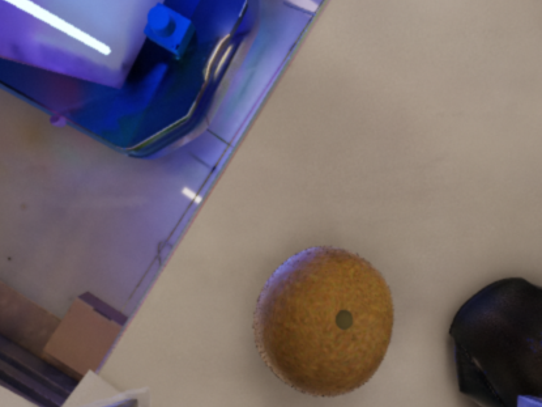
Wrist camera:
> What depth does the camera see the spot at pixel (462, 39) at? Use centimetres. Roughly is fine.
Close to 18 centimetres.
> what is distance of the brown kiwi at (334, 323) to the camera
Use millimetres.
Roughly 117 millimetres from the viewpoint.
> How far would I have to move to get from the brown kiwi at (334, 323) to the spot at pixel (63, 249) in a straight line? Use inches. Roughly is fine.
I'd say 39 inches.
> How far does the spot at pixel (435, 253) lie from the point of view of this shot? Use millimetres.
Roughly 179 millimetres from the viewpoint.
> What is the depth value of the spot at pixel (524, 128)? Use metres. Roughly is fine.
It's about 0.17 metres away.
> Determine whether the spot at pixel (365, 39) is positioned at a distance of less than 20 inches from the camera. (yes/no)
Yes
